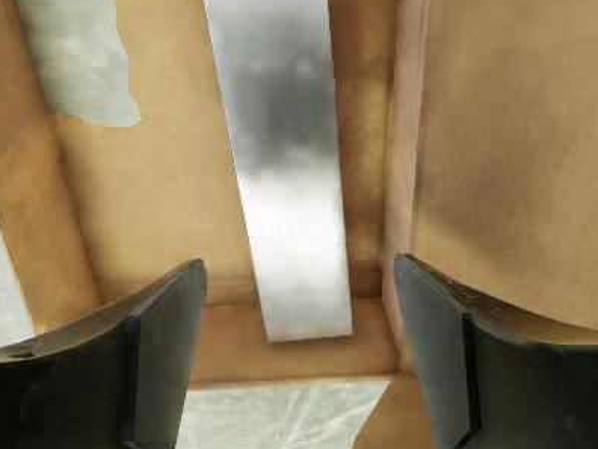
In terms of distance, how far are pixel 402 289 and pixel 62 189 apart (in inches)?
7.36

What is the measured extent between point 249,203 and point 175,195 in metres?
0.06

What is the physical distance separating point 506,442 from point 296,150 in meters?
0.13

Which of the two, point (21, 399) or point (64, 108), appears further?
point (64, 108)

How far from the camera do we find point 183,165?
8.82 inches

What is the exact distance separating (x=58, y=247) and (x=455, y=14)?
21.5 cm

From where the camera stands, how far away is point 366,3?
186mm

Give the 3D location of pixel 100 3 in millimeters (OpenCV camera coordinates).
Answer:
(-93, -106, 187)

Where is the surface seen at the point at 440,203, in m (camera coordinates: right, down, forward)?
(0.056, -0.010, 0.159)

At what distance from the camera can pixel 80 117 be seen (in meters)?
0.21

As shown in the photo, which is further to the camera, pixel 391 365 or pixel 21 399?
pixel 391 365

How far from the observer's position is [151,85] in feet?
0.67

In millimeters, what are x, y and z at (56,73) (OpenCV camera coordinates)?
(-121, -77, 202)

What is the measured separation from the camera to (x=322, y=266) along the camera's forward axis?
0.21 metres

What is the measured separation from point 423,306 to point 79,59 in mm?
197

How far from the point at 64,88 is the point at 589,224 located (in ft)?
0.77

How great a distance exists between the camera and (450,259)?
163 millimetres

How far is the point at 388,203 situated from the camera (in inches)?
9.01

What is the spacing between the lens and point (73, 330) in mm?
87

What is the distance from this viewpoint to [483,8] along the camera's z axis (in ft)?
0.40
